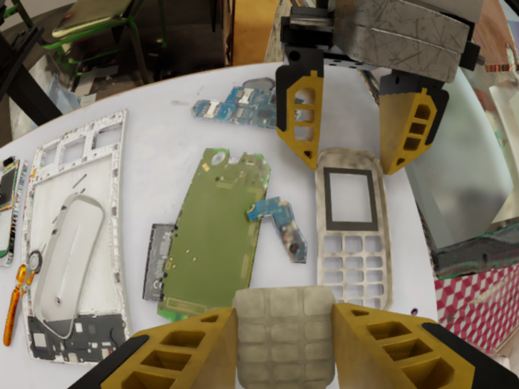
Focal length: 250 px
Needed: the hand-frame displacement taking the fingertips to the large green circuit board near (227, 186).
1) 3.5 centimetres right, 2.3 centimetres down and 9.3 centimetres forward
2) 3.5 centimetres left, 2.3 centimetres down and 9.3 centimetres forward
3) 3.5 centimetres left, 2.3 centimetres up and 9.3 centimetres forward
4) 3.5 centimetres right, 2.3 centimetres up and 9.3 centimetres forward
=> 3)
In order to align with the black battery, should the arm translate left or right?
1) left
2) right
=> 1)
Tell me the along-axis distance from the gripper's tips to the black battery.
1) 3.6 centimetres
2) 10.4 centimetres
3) 7.3 centimetres
4) 5.1 centimetres
=> 4)
How far ahead of the fingertips, along the approach axis, is the small blue circuit board near (284, 210)?
1) 8.2 centimetres
2) 4.0 centimetres
=> 1)
